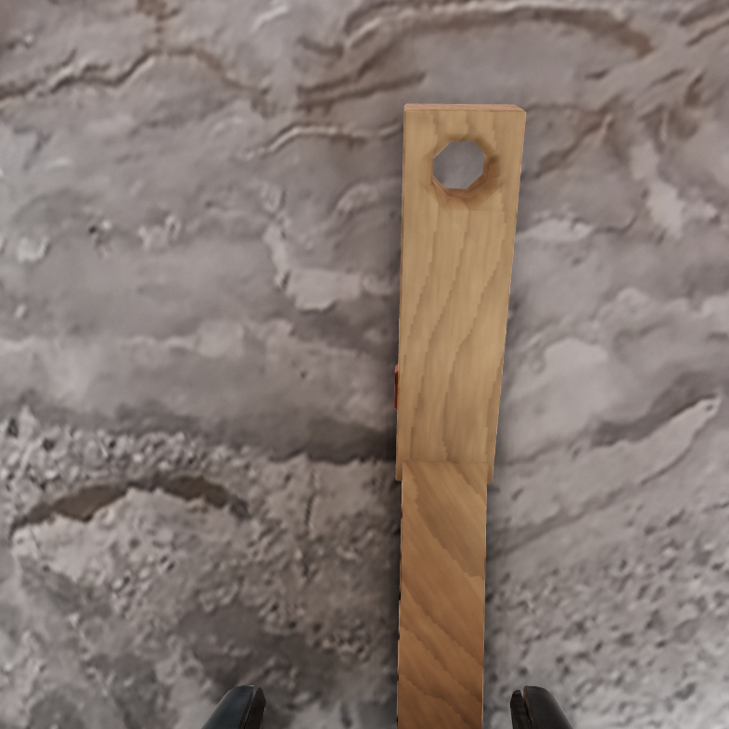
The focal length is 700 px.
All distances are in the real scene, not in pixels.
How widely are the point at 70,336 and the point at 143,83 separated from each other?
0.150ft

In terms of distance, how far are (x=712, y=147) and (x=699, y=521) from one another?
0.06 m

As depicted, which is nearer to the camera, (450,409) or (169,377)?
(450,409)

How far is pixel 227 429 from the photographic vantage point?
0.388 ft

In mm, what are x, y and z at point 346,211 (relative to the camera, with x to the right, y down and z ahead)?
(-3, -26, 120)

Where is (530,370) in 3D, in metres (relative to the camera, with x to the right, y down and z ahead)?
(0.028, 0.001, 0.117)

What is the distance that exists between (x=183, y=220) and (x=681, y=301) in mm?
85

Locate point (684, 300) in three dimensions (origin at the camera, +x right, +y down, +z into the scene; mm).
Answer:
(53, -11, 116)

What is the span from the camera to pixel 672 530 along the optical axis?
0.11 metres

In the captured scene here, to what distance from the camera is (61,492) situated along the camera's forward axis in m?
0.12

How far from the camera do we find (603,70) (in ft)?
0.39

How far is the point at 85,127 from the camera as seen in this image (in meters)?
0.12

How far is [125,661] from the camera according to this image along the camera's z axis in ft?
0.38

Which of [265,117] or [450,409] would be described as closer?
[450,409]

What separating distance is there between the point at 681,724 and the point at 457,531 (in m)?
0.05

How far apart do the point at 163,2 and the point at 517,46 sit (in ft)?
0.20

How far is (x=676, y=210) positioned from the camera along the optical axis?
117 mm

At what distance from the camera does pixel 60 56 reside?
0.12 meters

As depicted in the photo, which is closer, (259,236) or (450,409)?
(450,409)

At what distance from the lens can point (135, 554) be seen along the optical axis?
0.386 ft

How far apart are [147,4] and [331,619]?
0.11 metres
